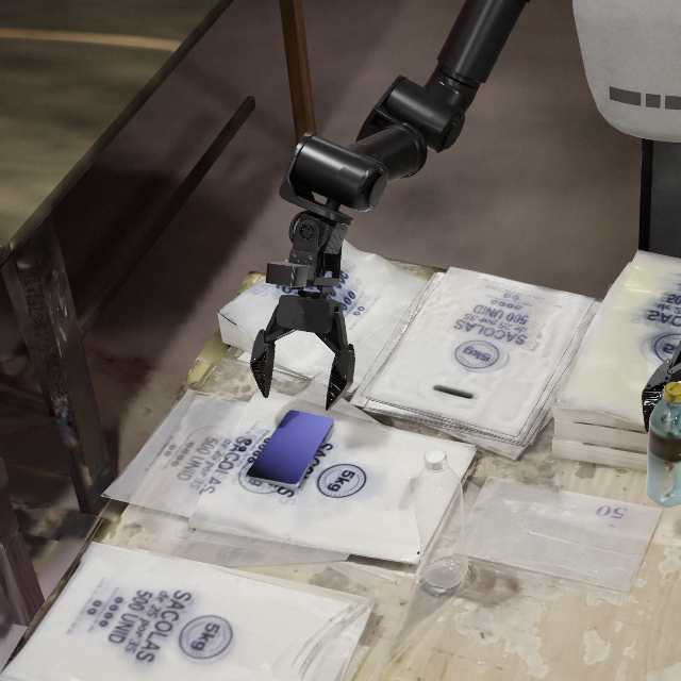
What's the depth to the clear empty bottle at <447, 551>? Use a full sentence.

The z-distance from the camera to the clear empty bottle at <447, 551> is 2.01 metres.

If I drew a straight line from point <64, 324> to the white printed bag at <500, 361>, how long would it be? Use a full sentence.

The distance of point <64, 324> from the white printed bag at <500, 361> is about 1.04 metres.

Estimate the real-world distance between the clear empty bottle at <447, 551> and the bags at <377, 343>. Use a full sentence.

The actual distance between the clear empty bottle at <447, 551> and the bags at <377, 343> is close to 0.55 metres.

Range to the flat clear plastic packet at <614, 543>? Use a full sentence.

The flat clear plastic packet at <614, 543> sits 2.09 metres from the camera.

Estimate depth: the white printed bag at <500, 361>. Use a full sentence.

The estimated depth of the white printed bag at <500, 361> from the camera is 2.41 metres.

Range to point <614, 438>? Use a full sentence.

Along the camera's viewing axis, point <614, 438> is 2.19 metres out.

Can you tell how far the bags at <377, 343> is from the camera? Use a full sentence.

The estimated depth of the bags at <377, 343> from the camera is 2.49 metres.

